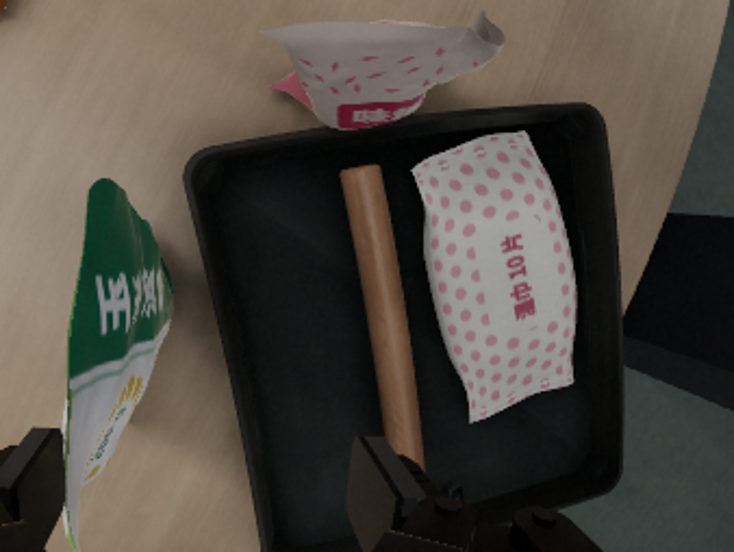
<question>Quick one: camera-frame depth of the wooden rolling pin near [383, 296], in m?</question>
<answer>0.369</answer>
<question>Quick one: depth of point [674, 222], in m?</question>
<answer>0.587</answer>
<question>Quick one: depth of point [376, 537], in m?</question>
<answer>0.121</answer>
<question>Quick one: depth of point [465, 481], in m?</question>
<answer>0.427</answer>
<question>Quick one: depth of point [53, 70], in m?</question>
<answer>0.326</answer>
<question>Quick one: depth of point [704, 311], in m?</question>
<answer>0.498</answer>
